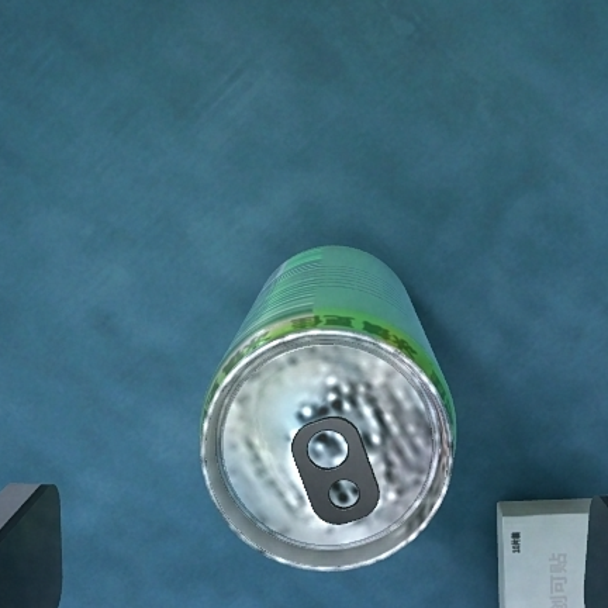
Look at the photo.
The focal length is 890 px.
[request] is the green drink can over 0.03 m wide
[reply] yes
